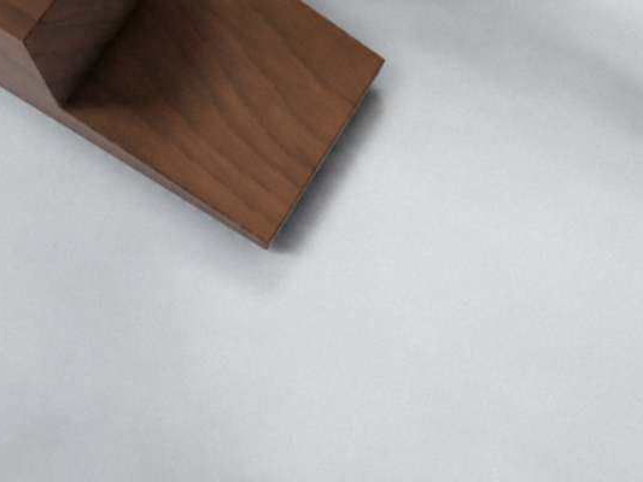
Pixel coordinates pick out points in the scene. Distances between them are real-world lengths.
[request] Compute the norm of the vector from the spot at [573, 81] to the spot at [243, 327].
[reply] 80 millimeters
[request] At what distance from the camera does the spot at [573, 81] appear?
[reply] 154 millimeters
[request] Say the depth of the spot at [66, 474].
[reply] 129 millimeters
[request] Compute the depth of the spot at [118, 199] in camera coordinates.
[reply] 139 millimeters
[request] What's the distance from my viewpoint to the spot at [83, 303]?
[reply] 134 millimeters
[request] Is distance camera to the spot at [241, 381] smaller than 200 millimeters?
[reply] yes
